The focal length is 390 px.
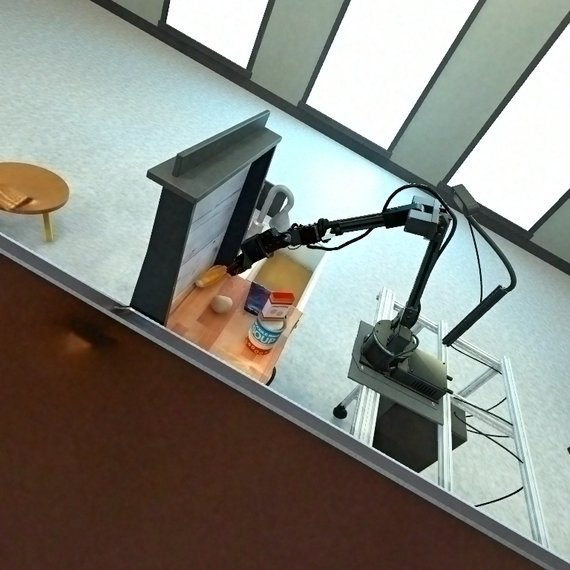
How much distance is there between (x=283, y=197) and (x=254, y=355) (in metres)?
0.577

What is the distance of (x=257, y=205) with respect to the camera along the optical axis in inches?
49.96

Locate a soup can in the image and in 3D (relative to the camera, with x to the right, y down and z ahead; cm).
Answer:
[266, 330], at (-3.8, 9.3, 79.8)

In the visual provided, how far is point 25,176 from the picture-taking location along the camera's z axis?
146.3cm

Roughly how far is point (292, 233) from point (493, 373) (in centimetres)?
81.0

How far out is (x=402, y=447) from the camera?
1.168 meters

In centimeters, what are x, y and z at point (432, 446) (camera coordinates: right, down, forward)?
(42.2, 46.2, 112.6)

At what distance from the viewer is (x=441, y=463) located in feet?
2.554

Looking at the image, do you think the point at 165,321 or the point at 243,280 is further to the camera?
the point at 243,280

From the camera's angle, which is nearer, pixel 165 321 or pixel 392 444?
pixel 165 321

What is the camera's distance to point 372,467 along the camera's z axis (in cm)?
56.8

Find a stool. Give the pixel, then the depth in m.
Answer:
(44, 192), 1.443 m

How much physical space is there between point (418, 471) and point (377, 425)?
217mm

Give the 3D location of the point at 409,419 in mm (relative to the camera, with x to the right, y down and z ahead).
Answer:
(347, 376, 1098)

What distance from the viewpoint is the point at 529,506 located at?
2.625 ft

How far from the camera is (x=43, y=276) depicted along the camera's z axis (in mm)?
570

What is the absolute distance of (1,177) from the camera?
1.408 meters

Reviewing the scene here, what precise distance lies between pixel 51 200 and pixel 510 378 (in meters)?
1.617
